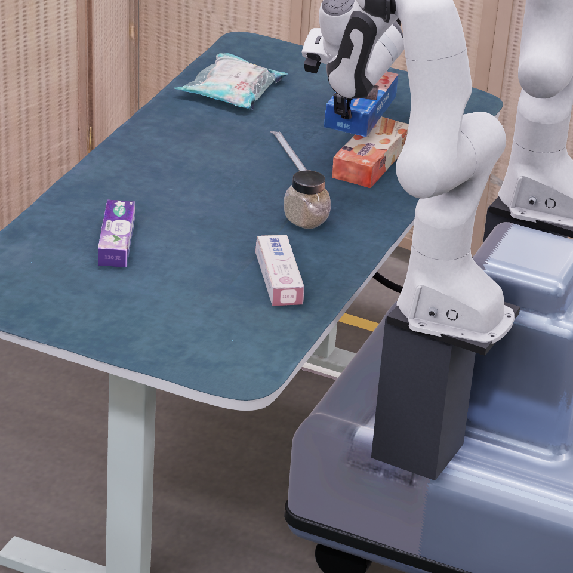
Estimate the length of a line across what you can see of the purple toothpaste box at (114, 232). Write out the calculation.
Actual size ≈ 6.2 cm
Opposite edges: (100, 230), (131, 235)
Size in pixels = √((131 − 100)² + (235 − 230)²) = 31 px
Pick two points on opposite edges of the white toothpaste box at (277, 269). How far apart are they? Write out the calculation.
Actual size ≈ 7.2 cm
Opposite edges: (262, 275), (296, 264)
Size in pixels = √((296 − 262)² + (275 − 264)²) = 36 px
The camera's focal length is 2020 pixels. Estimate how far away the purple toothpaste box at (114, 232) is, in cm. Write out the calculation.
Depth = focal length × actual size / size in pixels = 2020 × 6.2 / 31 = 404.0 cm
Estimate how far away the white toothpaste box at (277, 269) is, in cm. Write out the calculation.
Depth = focal length × actual size / size in pixels = 2020 × 7.2 / 36 = 404.0 cm
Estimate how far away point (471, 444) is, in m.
4.10
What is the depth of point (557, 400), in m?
4.02
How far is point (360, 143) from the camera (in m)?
4.31
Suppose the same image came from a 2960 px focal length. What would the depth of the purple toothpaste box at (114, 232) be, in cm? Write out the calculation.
Depth = focal length × actual size / size in pixels = 2960 × 6.2 / 31 = 592.0 cm
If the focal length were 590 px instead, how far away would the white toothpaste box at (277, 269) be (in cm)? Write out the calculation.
Depth = focal length × actual size / size in pixels = 590 × 7.2 / 36 = 118.0 cm
